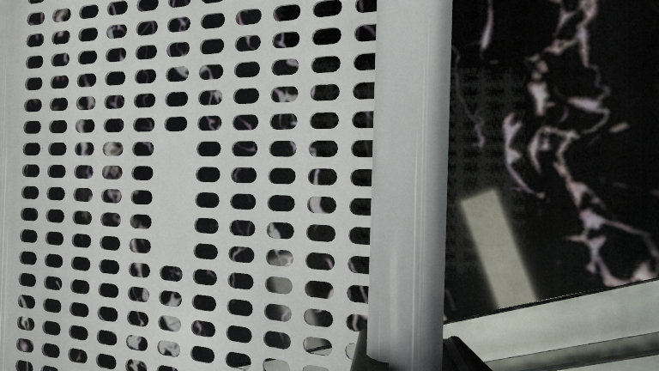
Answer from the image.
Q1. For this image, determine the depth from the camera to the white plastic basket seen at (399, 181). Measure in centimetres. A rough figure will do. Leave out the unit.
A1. 11

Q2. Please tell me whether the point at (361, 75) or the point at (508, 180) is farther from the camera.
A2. point at (508, 180)

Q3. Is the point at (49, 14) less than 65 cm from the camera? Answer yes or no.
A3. Yes

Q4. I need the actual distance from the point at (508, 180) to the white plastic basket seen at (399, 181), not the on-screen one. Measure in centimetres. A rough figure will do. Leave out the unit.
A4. 20

